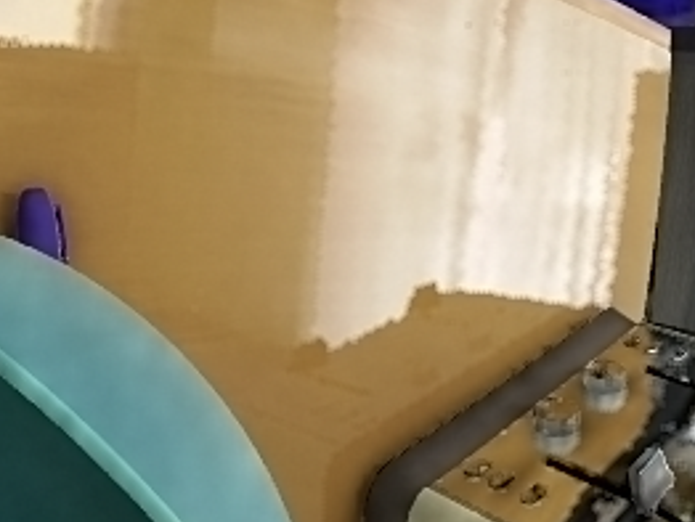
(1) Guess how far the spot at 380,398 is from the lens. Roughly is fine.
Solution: 39 cm
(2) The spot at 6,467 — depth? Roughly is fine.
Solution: 17 cm
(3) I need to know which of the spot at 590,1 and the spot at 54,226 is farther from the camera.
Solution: The spot at 590,1
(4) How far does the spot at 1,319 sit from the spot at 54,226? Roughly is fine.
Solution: 16 cm
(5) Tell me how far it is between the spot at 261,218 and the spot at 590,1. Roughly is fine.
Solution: 30 cm
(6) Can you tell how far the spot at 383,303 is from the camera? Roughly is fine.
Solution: 38 cm
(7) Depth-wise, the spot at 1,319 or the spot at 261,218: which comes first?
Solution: The spot at 1,319
